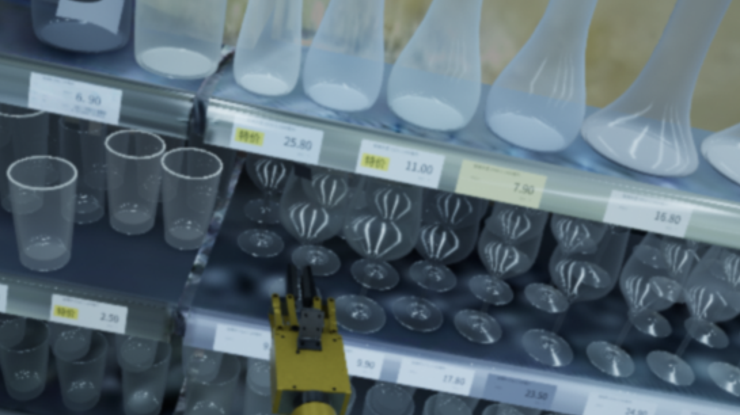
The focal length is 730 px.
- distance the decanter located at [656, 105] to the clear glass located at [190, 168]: 61.4 cm.
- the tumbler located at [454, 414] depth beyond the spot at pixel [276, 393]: 33.0 cm.
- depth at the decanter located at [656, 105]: 82.7 cm.
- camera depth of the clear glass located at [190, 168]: 103.3 cm.
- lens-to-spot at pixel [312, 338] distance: 85.5 cm.
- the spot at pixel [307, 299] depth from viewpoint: 94.0 cm.
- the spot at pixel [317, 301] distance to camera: 92.6 cm.
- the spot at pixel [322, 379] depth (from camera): 80.7 cm.
